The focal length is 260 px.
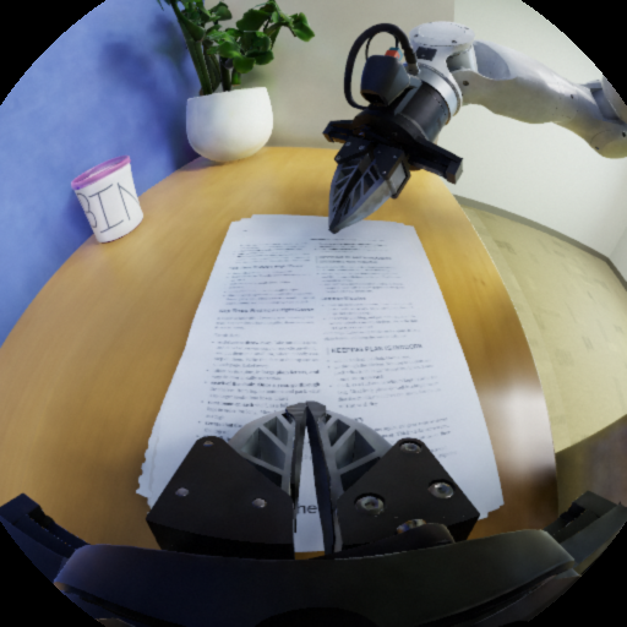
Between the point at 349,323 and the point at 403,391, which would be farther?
the point at 349,323

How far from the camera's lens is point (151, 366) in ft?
0.514

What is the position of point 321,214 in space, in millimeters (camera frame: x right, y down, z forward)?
(10, -119, 297)

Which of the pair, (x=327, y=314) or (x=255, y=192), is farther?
(x=255, y=192)

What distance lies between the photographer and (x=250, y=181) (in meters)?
0.375

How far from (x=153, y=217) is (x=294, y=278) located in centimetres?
25.5

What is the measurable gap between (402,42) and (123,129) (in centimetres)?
43.3

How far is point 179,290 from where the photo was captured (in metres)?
0.207

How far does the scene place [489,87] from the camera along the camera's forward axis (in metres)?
0.153

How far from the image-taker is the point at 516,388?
0.491 ft

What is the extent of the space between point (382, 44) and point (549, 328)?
1810 millimetres

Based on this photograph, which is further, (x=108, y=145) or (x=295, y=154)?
(x=295, y=154)

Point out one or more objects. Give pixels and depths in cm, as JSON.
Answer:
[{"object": "purple-rimmed container", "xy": [97, 197], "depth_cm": 21.5}, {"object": "white plant pot", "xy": [233, 120], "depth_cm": 37.0}]

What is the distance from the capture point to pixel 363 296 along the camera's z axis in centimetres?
20.3

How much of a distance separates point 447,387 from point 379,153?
190mm

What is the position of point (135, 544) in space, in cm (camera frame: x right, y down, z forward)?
(-10.0, 12.9, 7.8)

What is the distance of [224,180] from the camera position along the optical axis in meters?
0.385

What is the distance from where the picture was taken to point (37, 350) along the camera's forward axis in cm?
15.1
